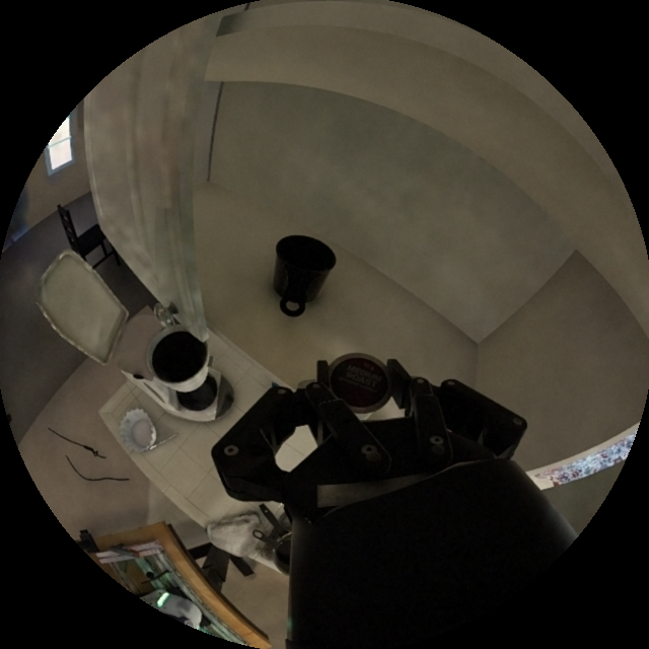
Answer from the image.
**Check whether the distance from the camera to the white paper filter at (141,425) is below 20 cm. Write 1 for yes and 0 for no.**
0

**Check whether the distance from the camera to the black scoop at (294,262) is below 40 cm. Write 1 for yes and 0 for no.**
1

**Check whether the distance from the camera to the grey cloth at (229,530) is below 84 cm. Write 1 for yes and 0 for no.**
1

**Check whether the distance from the camera to the coffee maker at (183,361) is below 30 cm. Write 1 for yes and 0 for no.**
0

**Check whether the distance from the camera to pixel (365,284) is below 90 cm. Write 1 for yes and 0 for no.**
1

**Check whether the distance from the camera to pixel (304,141) is below 20 cm. Write 1 for yes and 0 for no.**
0

**From the black scoop at (294,262), how far is the coffee maker at (183,361) in cm? Roughly is fine.**
35 cm

**How much more remote from the camera is pixel (244,342) than pixel (331,478) in cm? Roughly is fine.**
18 cm

